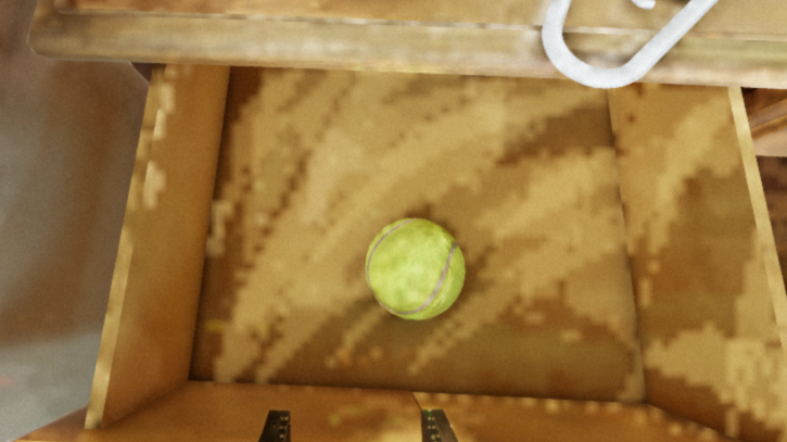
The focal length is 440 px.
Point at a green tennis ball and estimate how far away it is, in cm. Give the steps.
Position in the image: (406, 275)
Endpoints: (379, 232), (451, 305)
Size in pixels = sqrt((451 - 379)**2 + (305 - 232)**2) = 103 px
Physical size ~ 6.1 cm
Depth = focal length * physical size / size in pixels = 440 * 6.1 / 103 = 26.1 cm
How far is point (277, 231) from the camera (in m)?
0.322
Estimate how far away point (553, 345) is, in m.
0.300
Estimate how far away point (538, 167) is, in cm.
33.5
